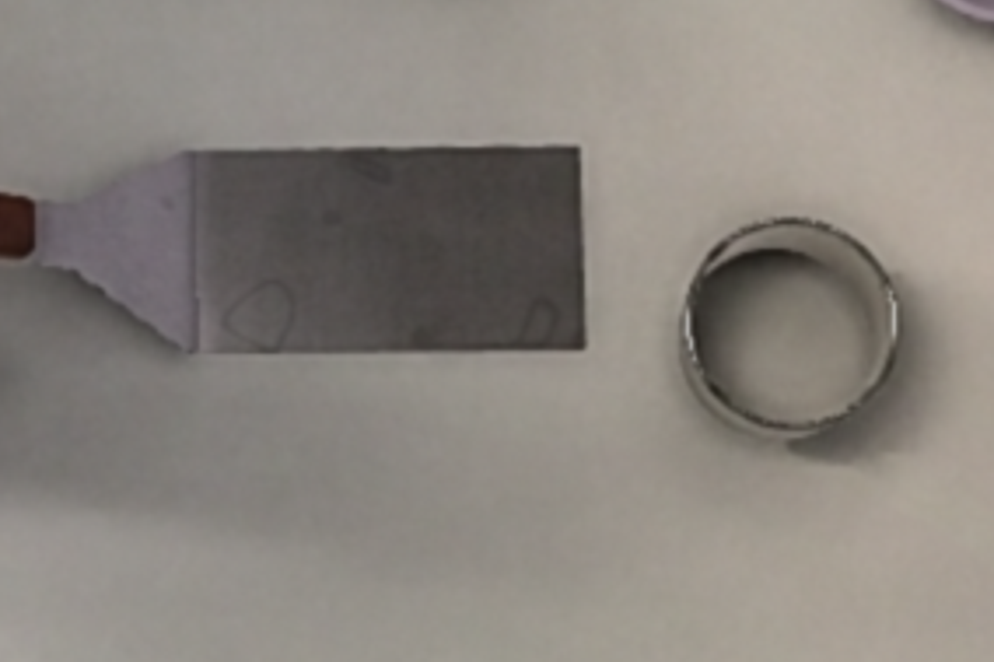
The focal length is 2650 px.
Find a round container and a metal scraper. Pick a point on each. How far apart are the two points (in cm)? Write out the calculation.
Round container: pixel (792, 229), depth: about 86.2 cm
Metal scraper: pixel (264, 246), depth: about 87.9 cm
Gap across the image: about 17.3 cm
Depth gap = 87.9 - 86.2 = 1.7 cm
Straight-line distance = sqrt(gap across the image^2 + depth gap^2) = sqrt(17.3^2 + 1.7^2) = 17.4 cm
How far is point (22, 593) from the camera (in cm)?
85.3
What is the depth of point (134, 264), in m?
0.862
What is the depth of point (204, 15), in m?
0.893
